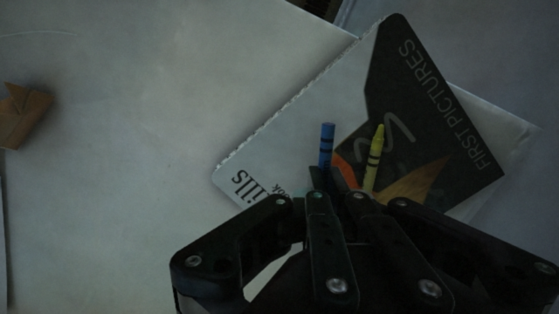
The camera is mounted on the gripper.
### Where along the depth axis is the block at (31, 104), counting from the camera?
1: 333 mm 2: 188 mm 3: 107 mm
2

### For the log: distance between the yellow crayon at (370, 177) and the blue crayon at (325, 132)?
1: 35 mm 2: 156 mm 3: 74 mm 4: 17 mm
3

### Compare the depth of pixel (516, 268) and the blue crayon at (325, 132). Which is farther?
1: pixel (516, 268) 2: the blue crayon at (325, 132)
2

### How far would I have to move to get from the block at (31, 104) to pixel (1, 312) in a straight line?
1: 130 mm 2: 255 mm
2

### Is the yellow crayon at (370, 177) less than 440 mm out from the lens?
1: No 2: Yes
2

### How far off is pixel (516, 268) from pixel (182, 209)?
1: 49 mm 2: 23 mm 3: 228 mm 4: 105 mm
3

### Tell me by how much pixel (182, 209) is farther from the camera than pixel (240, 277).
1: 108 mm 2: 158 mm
2

